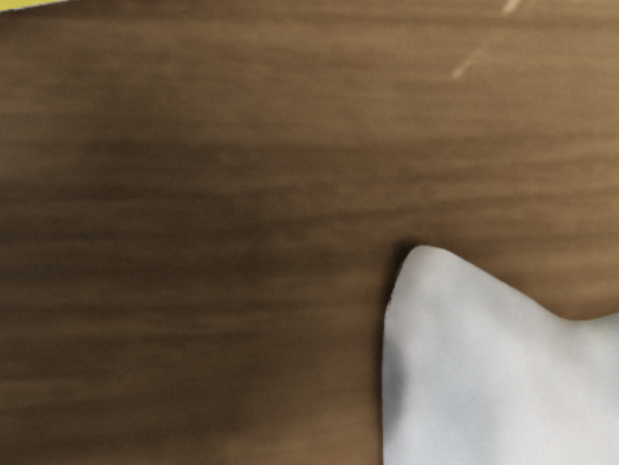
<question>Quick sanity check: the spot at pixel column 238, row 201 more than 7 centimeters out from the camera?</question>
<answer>Yes.</answer>
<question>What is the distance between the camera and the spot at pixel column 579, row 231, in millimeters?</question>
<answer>It's 210 millimeters away.</answer>
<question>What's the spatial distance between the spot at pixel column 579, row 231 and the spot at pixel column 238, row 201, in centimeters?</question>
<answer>Close to 8.0 centimeters.</answer>
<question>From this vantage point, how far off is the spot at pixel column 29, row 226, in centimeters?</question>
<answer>14.9 centimeters or so.</answer>
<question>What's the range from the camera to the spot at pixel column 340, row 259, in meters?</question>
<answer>Maybe 0.180 meters.</answer>
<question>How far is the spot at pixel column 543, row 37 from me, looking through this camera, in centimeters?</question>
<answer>I'd say 20.1 centimeters.</answer>
